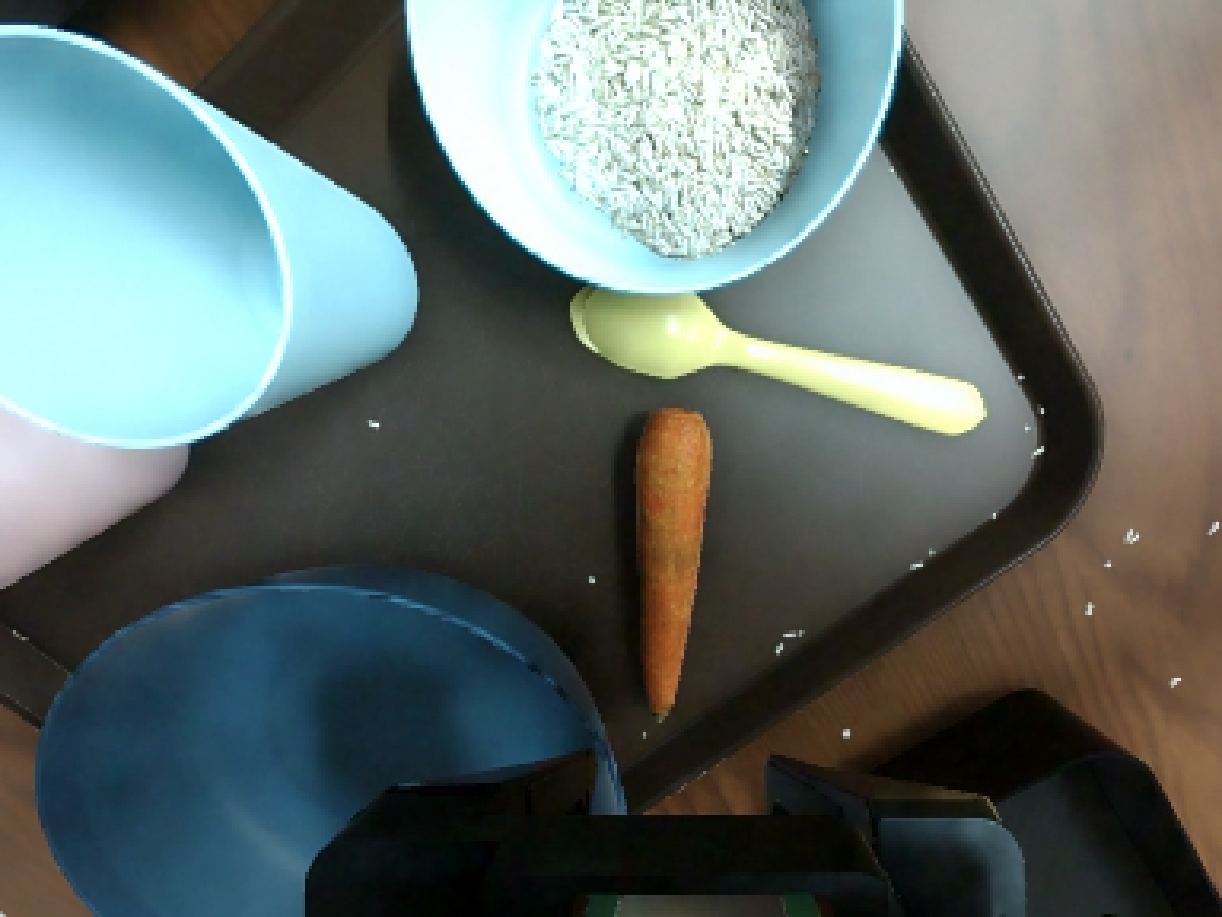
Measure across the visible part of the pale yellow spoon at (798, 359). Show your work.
True size ≈ 15.7 cm
Opposite edges: (570, 314), (979, 395)
Apparent size = √((979 − 570)² + (395 − 314)²) = 417 px
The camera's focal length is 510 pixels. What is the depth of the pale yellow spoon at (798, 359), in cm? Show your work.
Depth = focal length × true size ÷ apparent size = 510 × 15.7 ÷ 417 = 19.2 cm
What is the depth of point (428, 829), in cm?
6.8
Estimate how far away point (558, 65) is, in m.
0.16
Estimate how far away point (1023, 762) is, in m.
0.21
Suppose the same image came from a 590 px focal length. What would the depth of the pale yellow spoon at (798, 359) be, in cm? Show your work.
Depth = focal length × true size ÷ apparent size = 590 × 15.7 ÷ 417 = 22.2 cm
